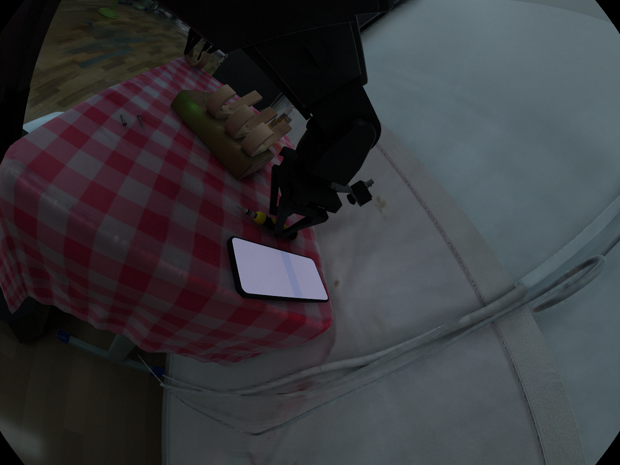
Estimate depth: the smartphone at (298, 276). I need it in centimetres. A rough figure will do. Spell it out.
Thirty-four centimetres
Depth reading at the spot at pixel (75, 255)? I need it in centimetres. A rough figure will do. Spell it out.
Sixteen centimetres
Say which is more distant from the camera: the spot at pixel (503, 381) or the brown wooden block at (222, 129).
The brown wooden block at (222, 129)
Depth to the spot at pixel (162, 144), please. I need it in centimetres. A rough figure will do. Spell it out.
Twenty-nine centimetres
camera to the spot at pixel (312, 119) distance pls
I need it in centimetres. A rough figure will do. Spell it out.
Twenty-nine centimetres
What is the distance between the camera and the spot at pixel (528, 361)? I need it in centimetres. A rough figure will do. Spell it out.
Sixteen centimetres
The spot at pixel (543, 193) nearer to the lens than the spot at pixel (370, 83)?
Yes
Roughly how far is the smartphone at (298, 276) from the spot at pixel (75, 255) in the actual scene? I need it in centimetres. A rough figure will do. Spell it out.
Twenty-seven centimetres
